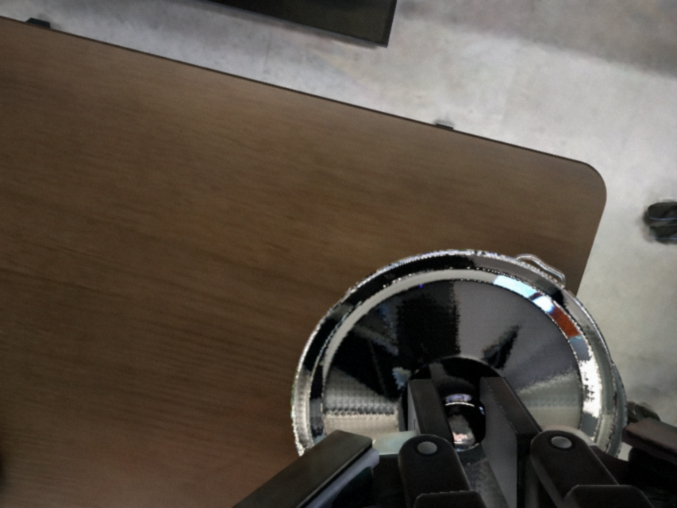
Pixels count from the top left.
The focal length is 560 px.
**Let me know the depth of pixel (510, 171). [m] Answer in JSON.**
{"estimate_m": 0.248}

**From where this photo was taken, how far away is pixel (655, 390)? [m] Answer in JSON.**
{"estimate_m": 0.990}

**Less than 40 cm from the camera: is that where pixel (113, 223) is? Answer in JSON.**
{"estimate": true}

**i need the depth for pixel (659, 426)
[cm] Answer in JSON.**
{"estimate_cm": 11.4}

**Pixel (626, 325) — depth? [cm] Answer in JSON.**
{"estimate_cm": 97.1}

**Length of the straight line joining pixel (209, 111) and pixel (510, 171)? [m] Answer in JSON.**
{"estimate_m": 0.135}

